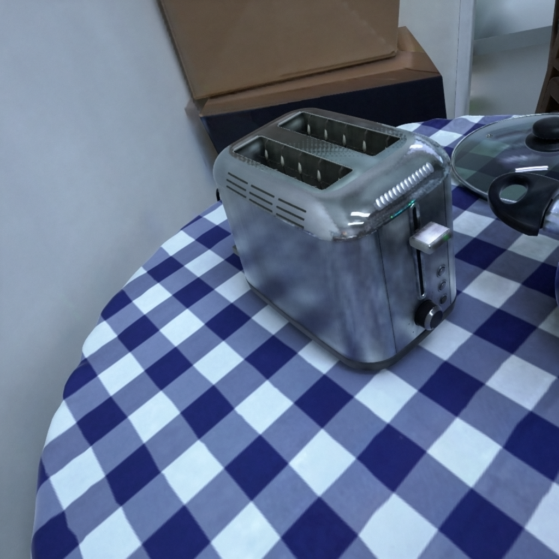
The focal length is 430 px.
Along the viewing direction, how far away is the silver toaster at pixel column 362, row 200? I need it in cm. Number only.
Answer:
32.4
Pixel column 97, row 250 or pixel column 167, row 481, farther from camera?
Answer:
pixel column 97, row 250
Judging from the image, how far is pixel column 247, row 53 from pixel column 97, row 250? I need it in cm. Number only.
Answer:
60.8
